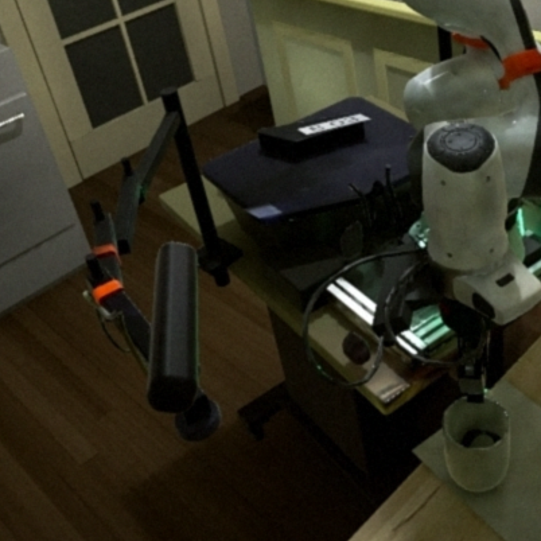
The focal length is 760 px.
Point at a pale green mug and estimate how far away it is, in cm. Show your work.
Position in the image: (483, 473)
Endpoints: (444, 444), (509, 438)
Span in pixels = sqrt((509 - 444)^2 + (444 - 438)^2) = 65 px
Physical span: about 7.9 cm
Distance from the camera = focal length * physical span / span in pixels = 760 * 7.9 / 65 = 92.4 cm
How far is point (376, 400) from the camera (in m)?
1.208
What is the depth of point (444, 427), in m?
0.925
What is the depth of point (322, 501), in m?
2.007
